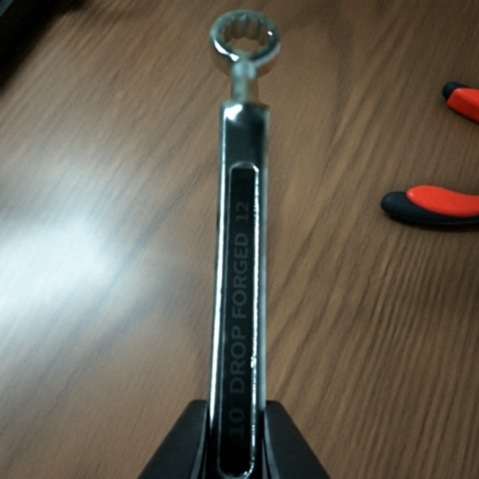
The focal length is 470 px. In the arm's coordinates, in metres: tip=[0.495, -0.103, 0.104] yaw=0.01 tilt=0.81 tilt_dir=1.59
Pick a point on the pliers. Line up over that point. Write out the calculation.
Pliers: at (440, 211)
Where the gripper would land: (235, 432)
Error right in the image ≈ 0.101 m
Error up in the image ≈ 0.104 m
Image right, in the arm's axes = (cos(yaw), sin(yaw)) = (cos(0.01), sin(0.01)) = (1.000, 0.010)
Image up, in the arm's axes = (-sin(yaw), cos(yaw)) = (-0.010, 1.000)
Move = error right · image right + error up · image up = 0.101 · (1.000, 0.010) + 0.104 · (-0.010, 1.000) = (0.100, 0.105) m
Goal = tip + move = (0.495, -0.103) + (0.100, 0.105) = (0.595, 0.002) m
Distance to move = √(0.100² + 0.105²) = 0.145 m
Lined up to begin with (within 0.02 m)? 0.145 ≥ 0.02, so no
